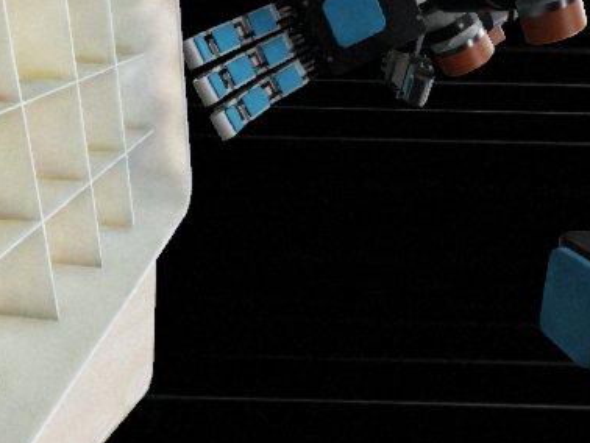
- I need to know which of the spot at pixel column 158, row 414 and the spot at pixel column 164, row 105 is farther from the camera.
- the spot at pixel column 158, row 414
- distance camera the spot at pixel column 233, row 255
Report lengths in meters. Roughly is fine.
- 1.6 m from the camera.
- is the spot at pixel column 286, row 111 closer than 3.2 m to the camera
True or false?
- True.
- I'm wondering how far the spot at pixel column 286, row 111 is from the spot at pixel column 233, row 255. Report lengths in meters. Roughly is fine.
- About 0.5 m apart.
